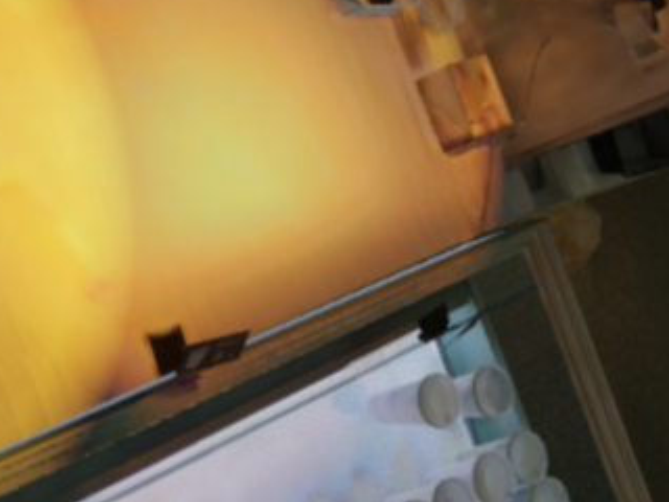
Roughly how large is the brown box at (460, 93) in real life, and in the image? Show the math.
Actual size ≈ 12.8 cm
Edge pixels: (448, 62), (478, 139)
Size in the image = sqrt((478 - 448)^2 + (139 - 62)^2) = 83 px
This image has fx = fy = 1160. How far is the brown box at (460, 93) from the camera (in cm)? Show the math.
Depth = focal length * actual size / size in the image = 1160 * 12.8 / 83 = 178.9 cm
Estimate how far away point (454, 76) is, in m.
1.727
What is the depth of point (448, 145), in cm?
179.8
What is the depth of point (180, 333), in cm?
140.3
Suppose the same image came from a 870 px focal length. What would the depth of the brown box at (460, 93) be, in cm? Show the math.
Depth = focal length * actual size / size in the image = 870 * 12.8 / 83 = 134.2 cm
